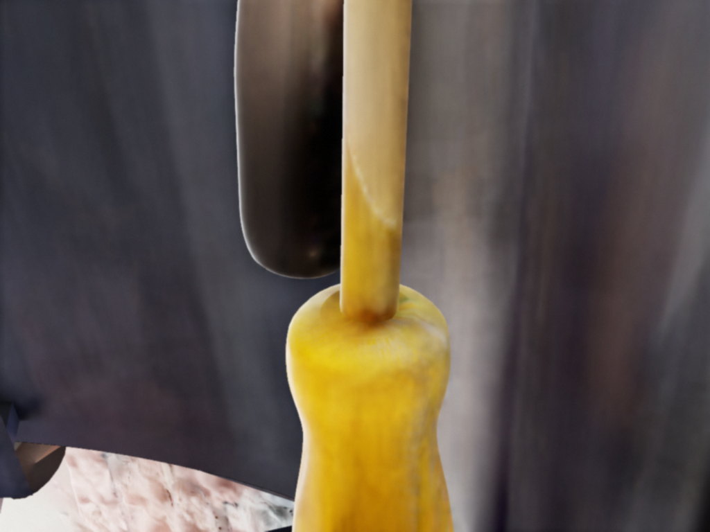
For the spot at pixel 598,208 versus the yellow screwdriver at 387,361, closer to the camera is the yellow screwdriver at 387,361.
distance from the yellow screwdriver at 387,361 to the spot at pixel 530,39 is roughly 44 millimeters
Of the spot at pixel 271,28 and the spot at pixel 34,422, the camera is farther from the spot at pixel 34,422.
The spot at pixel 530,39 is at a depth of 97 millimeters.
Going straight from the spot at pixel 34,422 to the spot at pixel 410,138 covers 123 millimeters.
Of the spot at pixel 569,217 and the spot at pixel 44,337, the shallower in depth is the spot at pixel 569,217.
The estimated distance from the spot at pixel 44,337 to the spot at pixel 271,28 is 104 millimeters.
